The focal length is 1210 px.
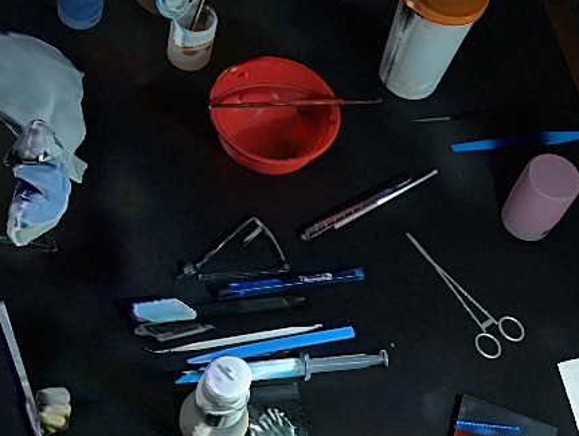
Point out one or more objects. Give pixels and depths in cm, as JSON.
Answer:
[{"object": "crumpled white cloth", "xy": [49, 93], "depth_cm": 99.8}, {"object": "small jar", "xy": [182, 55], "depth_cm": 108.1}]

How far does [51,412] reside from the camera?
0.871 meters

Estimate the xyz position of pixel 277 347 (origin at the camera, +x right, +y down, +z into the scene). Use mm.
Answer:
(-10, 103, 964)

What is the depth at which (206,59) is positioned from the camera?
3.593ft

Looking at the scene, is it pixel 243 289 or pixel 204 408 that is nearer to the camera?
pixel 204 408

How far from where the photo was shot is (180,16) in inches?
41.63

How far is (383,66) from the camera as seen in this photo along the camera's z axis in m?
1.117

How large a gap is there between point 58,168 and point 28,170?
2.5 centimetres

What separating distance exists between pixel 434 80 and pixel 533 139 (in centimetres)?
10.9

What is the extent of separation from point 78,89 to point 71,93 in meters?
0.021

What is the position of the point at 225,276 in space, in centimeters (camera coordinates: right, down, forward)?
(-5.3, 4.8, 98.8)

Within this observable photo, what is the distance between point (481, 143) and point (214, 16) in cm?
26.8

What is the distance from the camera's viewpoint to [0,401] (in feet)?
2.832

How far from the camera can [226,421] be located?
866mm

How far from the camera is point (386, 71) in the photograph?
111.4cm

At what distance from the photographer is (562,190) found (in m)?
1.010

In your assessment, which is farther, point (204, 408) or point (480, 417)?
point (480, 417)
